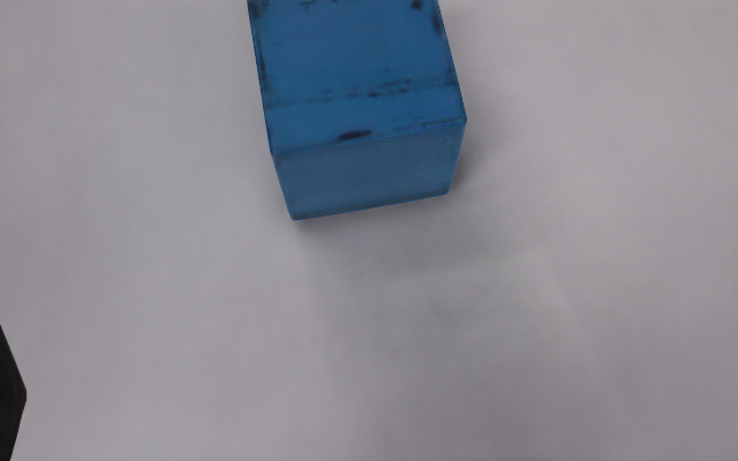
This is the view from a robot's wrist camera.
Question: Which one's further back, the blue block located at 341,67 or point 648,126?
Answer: That's point 648,126.

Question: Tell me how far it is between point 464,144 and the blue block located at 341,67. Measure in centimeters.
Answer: Roughly 6.2 cm.

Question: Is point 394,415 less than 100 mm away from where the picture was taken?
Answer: no

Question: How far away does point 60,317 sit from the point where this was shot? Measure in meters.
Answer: Roughly 0.221 m.

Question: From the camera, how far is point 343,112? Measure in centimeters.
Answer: Roughly 18.7 cm from the viewpoint.

